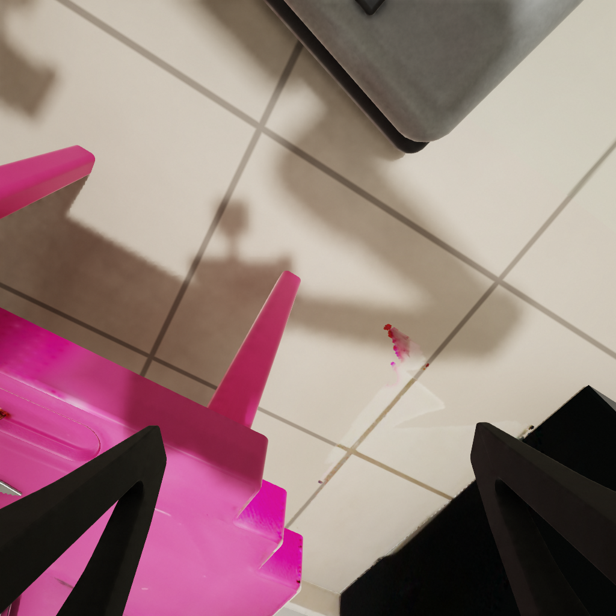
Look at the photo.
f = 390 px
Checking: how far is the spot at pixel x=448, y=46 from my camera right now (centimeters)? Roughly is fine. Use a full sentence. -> The z-distance from the camera to the spot at pixel x=448, y=46 is 36 cm.
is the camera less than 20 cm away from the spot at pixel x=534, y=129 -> No
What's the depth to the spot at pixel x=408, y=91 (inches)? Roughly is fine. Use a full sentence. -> From the viewpoint of this photo, the spot at pixel x=408, y=91 is 15 in away.
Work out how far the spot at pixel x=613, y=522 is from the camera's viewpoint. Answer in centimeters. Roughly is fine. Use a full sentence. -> Looking through the camera, the spot at pixel x=613, y=522 is about 6 cm away.
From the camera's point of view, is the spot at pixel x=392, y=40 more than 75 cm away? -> No
